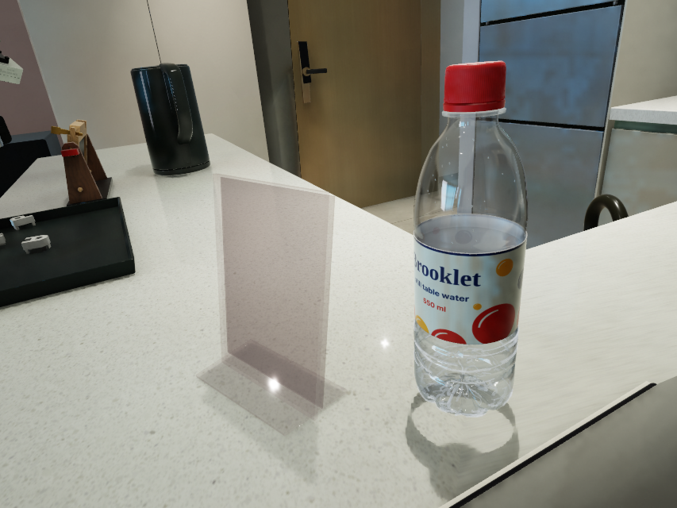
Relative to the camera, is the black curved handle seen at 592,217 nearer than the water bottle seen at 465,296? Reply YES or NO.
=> NO
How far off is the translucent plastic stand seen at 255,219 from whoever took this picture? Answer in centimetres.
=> About 27.5 centimeters
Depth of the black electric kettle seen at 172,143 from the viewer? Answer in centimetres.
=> About 100.6 centimeters
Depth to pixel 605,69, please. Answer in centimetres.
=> About 146.8 centimeters
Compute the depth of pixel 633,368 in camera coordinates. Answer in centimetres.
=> About 31.3 centimeters
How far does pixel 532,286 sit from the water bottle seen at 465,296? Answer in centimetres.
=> About 22.3 centimeters
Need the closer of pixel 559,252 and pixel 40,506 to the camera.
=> Pixel 40,506
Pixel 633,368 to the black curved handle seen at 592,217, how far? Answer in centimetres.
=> About 44.8 centimeters
